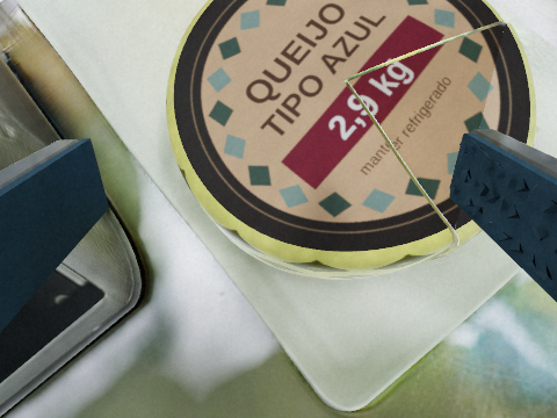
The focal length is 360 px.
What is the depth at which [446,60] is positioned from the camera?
0.623ft

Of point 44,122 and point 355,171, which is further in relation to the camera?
point 44,122

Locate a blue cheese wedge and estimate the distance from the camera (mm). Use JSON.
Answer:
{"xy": [455, 243], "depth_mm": 175}

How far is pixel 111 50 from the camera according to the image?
1.063ft

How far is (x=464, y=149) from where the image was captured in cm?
9.0

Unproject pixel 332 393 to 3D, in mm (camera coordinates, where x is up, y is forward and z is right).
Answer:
(-121, 236, 36)

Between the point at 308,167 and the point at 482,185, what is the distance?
4.04 inches

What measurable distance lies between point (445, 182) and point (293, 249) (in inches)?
3.16

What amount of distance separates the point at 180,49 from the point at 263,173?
9.1 centimetres

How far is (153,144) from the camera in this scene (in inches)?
11.63

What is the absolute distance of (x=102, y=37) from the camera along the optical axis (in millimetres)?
329

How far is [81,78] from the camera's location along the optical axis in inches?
12.57

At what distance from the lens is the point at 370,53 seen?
0.636 ft

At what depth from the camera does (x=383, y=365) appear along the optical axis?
23.7 centimetres

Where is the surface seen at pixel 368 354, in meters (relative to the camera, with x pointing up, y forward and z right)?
(-0.098, 0.240, 0.060)

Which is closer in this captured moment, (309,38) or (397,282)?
(309,38)

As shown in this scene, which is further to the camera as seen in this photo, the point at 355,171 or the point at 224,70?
the point at 224,70

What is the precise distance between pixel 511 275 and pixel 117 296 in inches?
10.65
